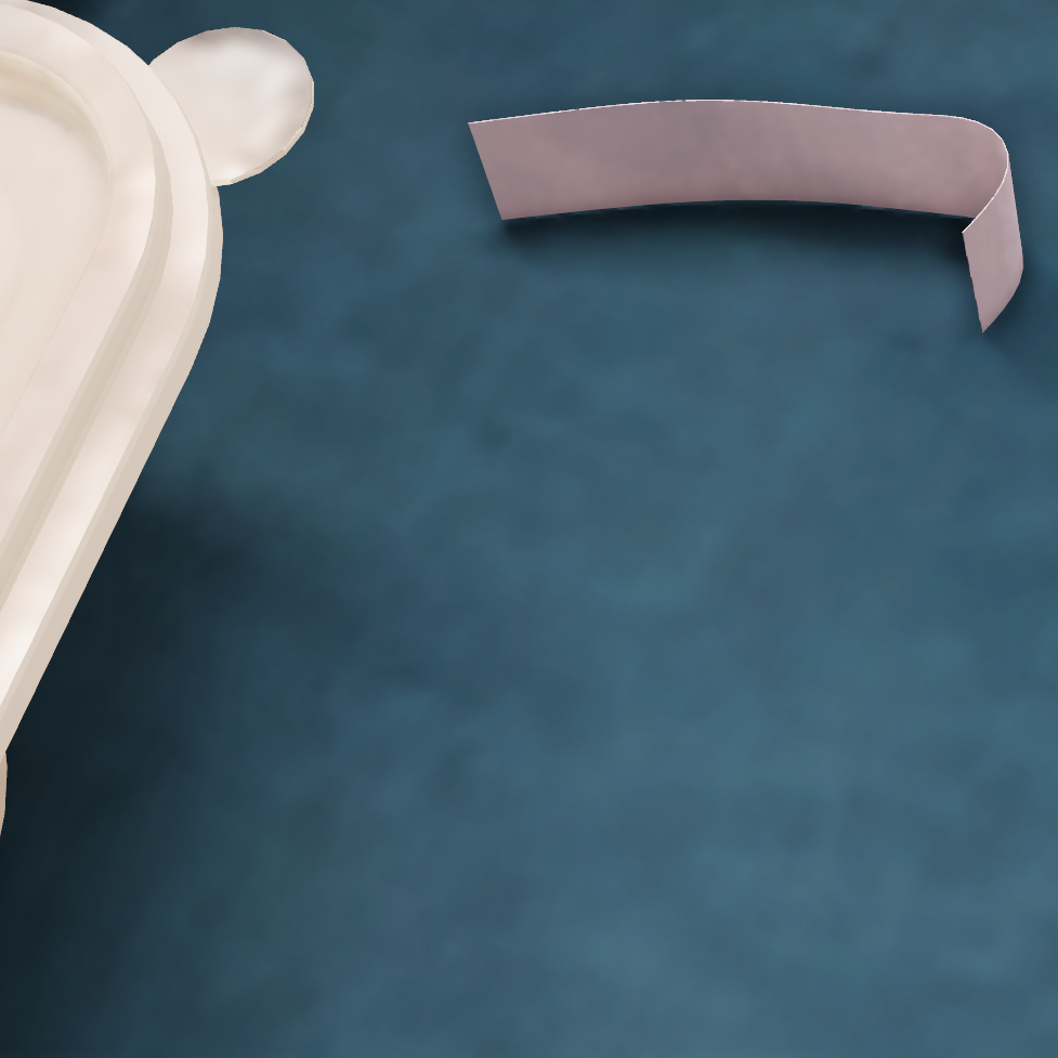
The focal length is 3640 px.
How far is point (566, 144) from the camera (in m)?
0.406
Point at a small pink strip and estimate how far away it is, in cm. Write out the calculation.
Pixel: (618, 167)
Opposite edges: (511, 116), (1019, 235)
Span in the image = sqrt((1019 - 511)^2 + (235 - 116)^2) = 522 px
True span: about 5.8 cm
Depth = focal length * true span / span in the image = 3640 * 5.8 / 522 = 40.4 cm
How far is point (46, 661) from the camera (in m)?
0.327
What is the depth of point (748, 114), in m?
0.399
